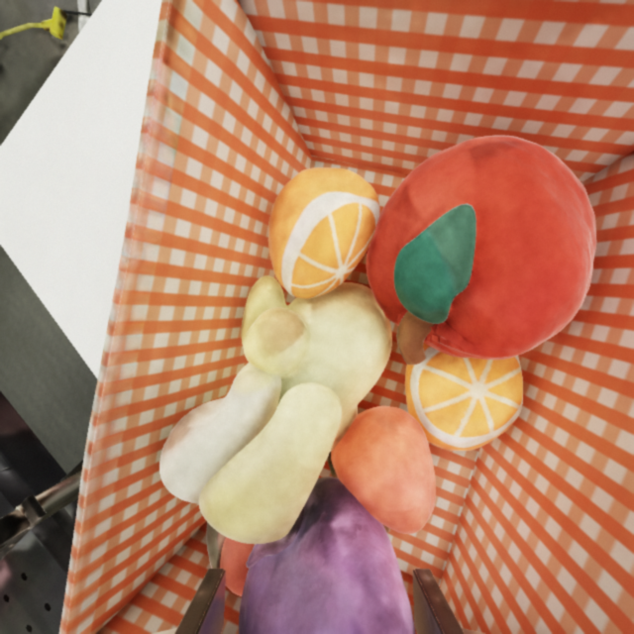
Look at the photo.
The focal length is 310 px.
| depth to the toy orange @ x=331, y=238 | 12.4 centimetres |
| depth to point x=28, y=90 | 116.9 centimetres |
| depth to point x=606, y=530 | 9.7 centimetres |
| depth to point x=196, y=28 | 9.7 centimetres |
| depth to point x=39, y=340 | 122.9 centimetres |
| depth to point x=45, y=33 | 113.7 centimetres |
